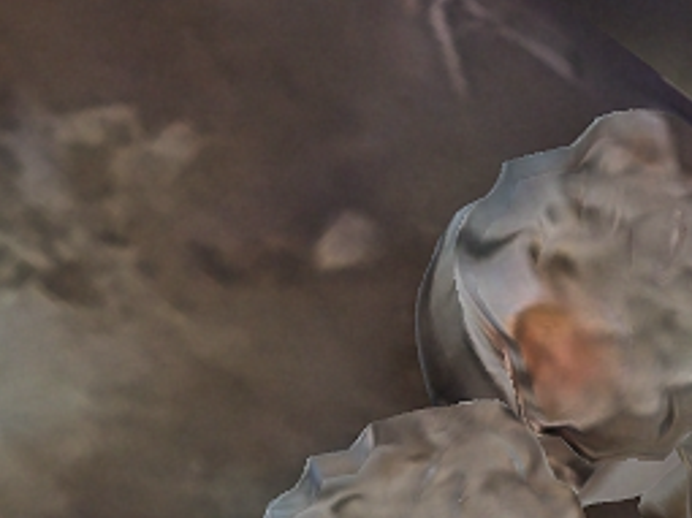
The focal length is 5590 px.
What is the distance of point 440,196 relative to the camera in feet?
1.989

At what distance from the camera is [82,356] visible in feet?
1.940

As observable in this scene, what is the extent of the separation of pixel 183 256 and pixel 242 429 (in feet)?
0.069

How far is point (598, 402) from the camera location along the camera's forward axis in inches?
22.75

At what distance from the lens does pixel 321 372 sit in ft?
1.951

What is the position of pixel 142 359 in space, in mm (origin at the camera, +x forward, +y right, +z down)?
(592, -22, 11)

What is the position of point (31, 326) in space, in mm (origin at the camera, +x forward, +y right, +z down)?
(592, -33, 7)

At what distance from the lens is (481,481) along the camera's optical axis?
56.7cm

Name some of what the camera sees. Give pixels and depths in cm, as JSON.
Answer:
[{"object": "dumpling", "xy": [690, 329], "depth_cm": 58.2}]

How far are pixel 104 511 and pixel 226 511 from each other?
1.3 cm

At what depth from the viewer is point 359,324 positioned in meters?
0.598

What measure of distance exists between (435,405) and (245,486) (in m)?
0.022

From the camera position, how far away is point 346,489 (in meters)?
0.570

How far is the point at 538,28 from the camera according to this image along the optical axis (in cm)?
61.6

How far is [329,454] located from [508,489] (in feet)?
0.062
